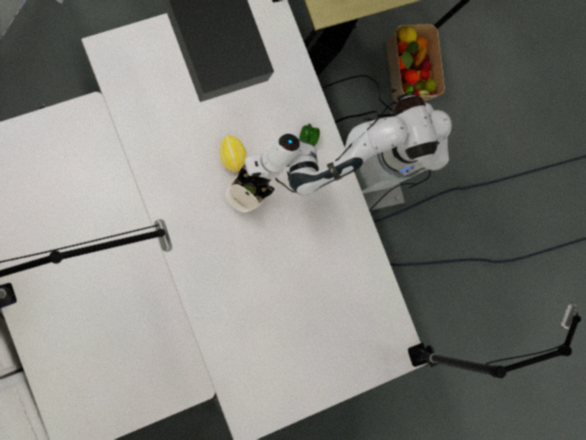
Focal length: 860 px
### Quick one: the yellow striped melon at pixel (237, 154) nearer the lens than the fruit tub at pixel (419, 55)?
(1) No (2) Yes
(2) Yes

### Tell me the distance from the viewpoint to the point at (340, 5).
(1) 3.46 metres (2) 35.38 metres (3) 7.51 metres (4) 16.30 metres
(1) 3.46 metres

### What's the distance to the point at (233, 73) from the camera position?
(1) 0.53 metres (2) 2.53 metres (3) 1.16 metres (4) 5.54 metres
(3) 1.16 metres

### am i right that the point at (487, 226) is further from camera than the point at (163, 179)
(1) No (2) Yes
(2) Yes

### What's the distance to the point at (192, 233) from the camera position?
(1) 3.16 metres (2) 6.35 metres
(1) 3.16 metres

